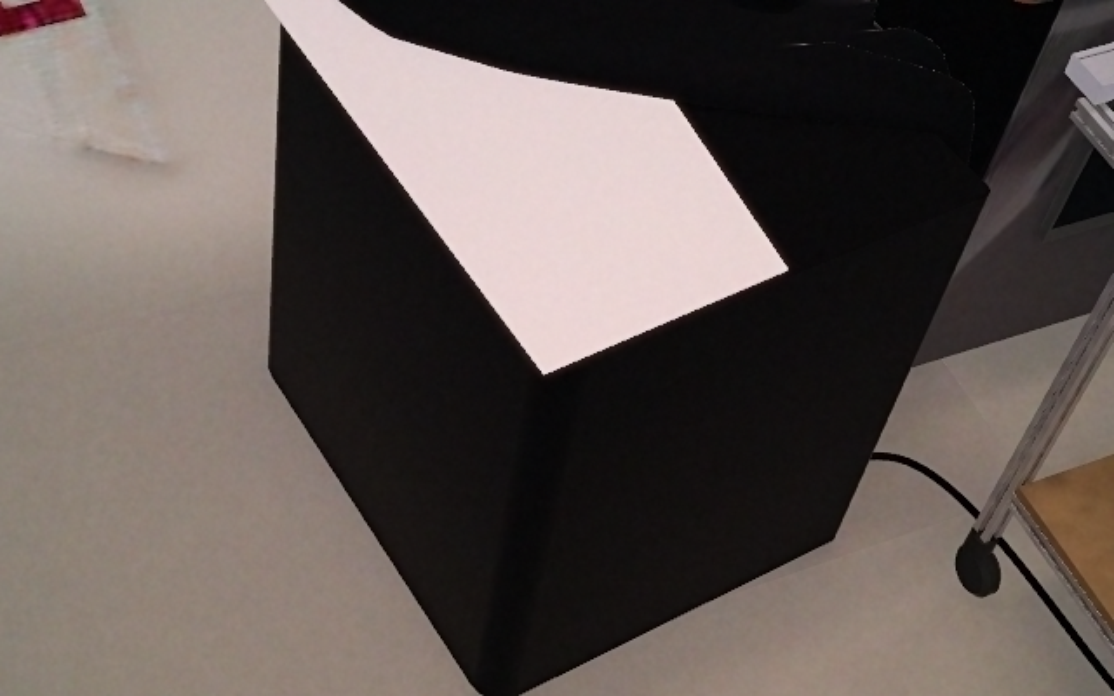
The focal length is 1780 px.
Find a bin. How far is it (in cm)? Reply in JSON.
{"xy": [500, 411], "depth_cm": 131.7}
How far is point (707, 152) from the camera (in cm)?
135.9
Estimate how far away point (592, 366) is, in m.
1.230
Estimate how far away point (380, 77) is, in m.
1.366
